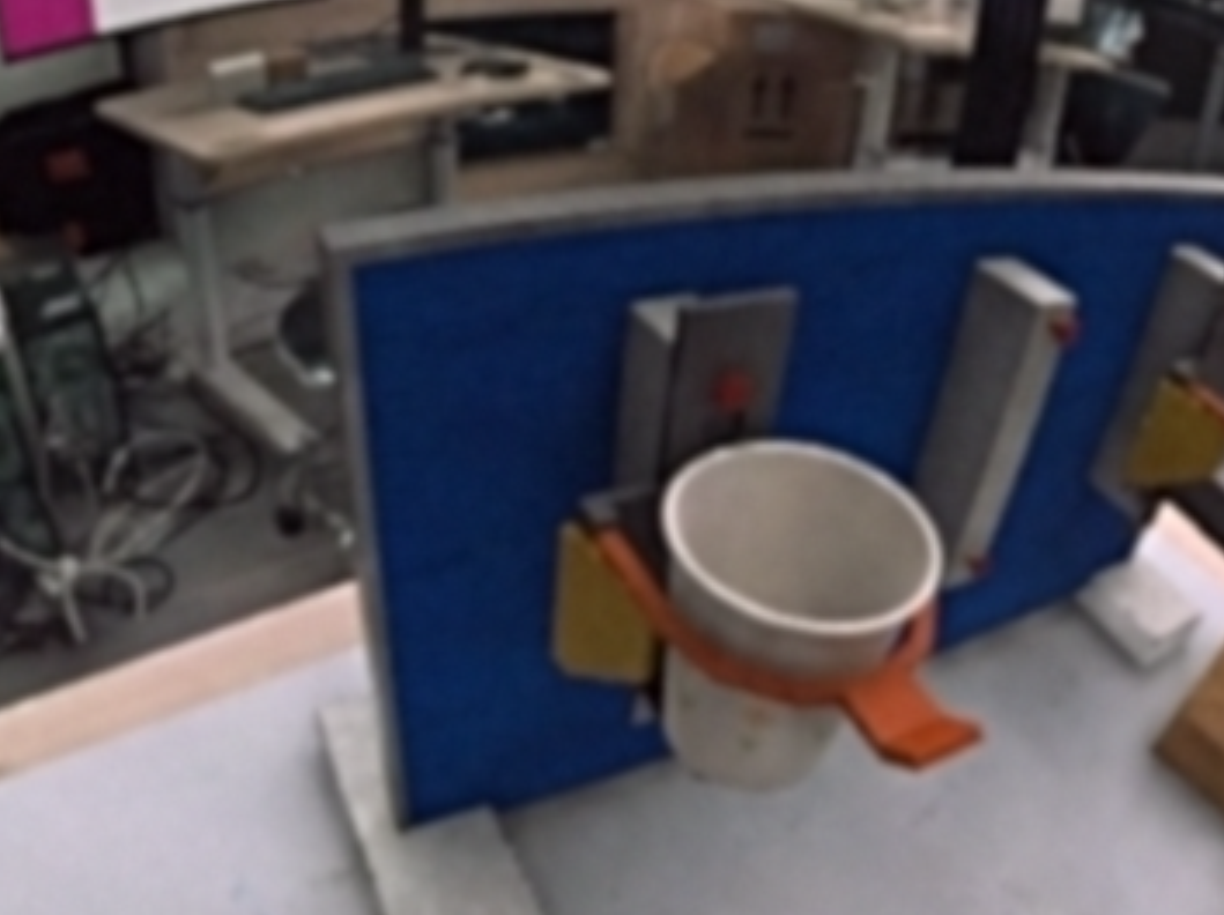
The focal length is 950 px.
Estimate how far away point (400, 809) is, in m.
0.387
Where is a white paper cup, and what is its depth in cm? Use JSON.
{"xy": [820, 521], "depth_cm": 26.5}
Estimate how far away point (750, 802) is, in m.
0.440
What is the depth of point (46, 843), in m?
0.418
